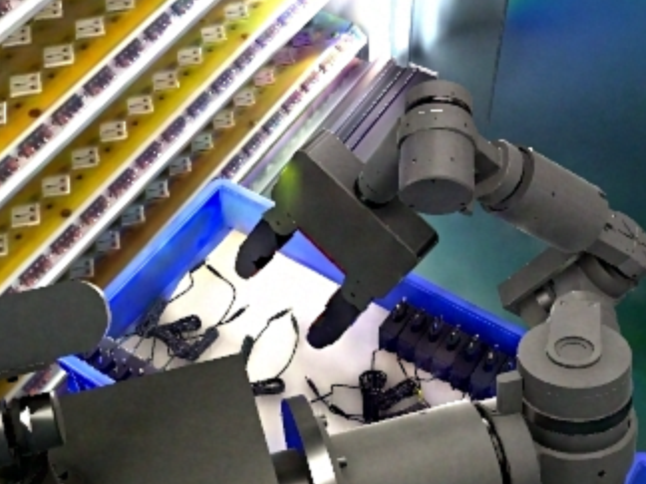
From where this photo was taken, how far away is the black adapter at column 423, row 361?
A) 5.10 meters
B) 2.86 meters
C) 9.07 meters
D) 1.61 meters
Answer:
D)
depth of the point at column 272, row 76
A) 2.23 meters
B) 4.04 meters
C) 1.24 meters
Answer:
A)
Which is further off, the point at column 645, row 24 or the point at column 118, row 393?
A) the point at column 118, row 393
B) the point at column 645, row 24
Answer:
B)
